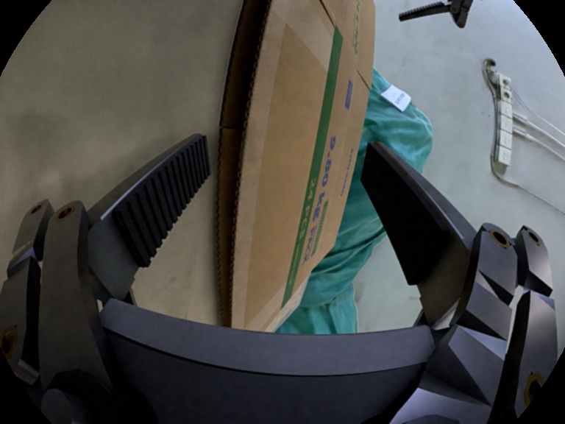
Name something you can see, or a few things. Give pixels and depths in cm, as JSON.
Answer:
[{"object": "brown cardboard box", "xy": [279, 156], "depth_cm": 17.7}, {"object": "white power strip", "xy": [502, 146], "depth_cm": 65.3}]

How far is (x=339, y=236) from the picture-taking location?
701 millimetres

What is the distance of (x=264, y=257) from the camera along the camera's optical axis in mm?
214

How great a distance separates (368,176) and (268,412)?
0.091 m

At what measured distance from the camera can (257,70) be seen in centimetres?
11.3

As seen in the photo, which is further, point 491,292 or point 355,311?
point 355,311

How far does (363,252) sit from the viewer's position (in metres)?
0.820

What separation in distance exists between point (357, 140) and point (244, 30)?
0.425 metres

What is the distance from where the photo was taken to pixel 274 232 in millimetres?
219

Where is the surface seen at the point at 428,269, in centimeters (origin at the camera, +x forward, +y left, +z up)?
(4.6, -3.8, -1.5)

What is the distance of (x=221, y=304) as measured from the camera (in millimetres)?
190

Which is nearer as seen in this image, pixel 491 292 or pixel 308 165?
pixel 491 292

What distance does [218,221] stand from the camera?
0.526ft

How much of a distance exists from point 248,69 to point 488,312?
17.5 centimetres

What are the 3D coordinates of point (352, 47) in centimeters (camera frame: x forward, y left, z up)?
(28.1, -12.0, 28.1)

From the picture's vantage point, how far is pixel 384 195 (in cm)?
7.2

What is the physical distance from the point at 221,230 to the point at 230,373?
15.3 cm

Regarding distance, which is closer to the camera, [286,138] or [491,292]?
[491,292]
